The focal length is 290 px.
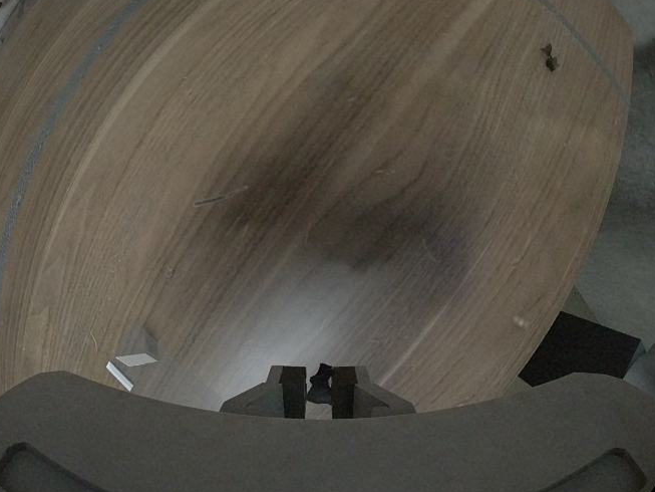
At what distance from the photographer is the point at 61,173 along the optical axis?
16.6cm

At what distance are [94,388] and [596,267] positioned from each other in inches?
56.91

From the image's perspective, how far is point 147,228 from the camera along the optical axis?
173 millimetres

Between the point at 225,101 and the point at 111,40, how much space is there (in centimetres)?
14.9

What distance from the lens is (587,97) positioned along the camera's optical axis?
0.180m

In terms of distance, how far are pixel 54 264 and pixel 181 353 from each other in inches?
5.68

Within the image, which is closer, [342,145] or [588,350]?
[342,145]

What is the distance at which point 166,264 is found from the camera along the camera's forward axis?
0.577 feet

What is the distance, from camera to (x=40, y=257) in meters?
0.170

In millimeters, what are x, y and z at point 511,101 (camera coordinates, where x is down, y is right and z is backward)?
(-112, 147, -177)

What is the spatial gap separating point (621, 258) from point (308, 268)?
3.910 ft

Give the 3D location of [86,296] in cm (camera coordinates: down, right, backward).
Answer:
(4.4, -19.4, -17.5)

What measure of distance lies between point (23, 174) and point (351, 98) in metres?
0.315

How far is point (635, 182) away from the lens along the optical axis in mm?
422

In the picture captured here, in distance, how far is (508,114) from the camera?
178mm

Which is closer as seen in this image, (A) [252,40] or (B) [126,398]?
(B) [126,398]

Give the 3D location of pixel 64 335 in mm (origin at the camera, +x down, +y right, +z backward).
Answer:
(86, -237, -176)

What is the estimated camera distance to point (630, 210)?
0.497m

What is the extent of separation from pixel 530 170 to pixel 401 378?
185 millimetres

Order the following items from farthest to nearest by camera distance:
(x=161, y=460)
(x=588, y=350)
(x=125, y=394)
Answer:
(x=588, y=350) → (x=125, y=394) → (x=161, y=460)

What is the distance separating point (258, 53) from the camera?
0.549 ft

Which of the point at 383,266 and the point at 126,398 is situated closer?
the point at 126,398

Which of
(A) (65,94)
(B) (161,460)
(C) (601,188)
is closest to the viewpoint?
(B) (161,460)
